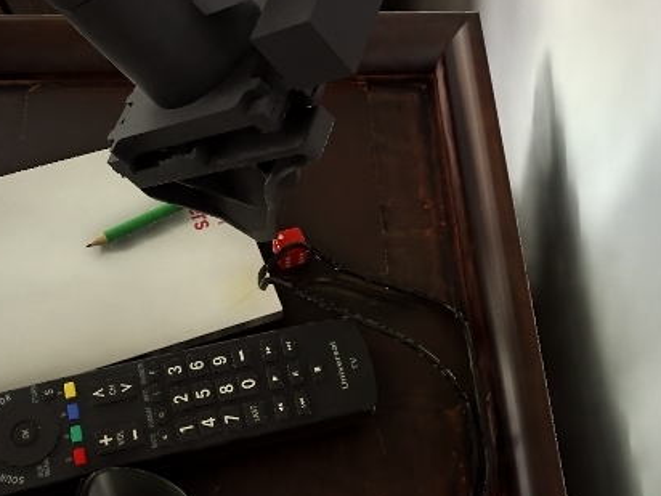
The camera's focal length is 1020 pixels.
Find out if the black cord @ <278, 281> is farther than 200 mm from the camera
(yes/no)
Yes.
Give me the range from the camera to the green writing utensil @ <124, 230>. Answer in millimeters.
519
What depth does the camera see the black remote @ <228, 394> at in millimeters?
465
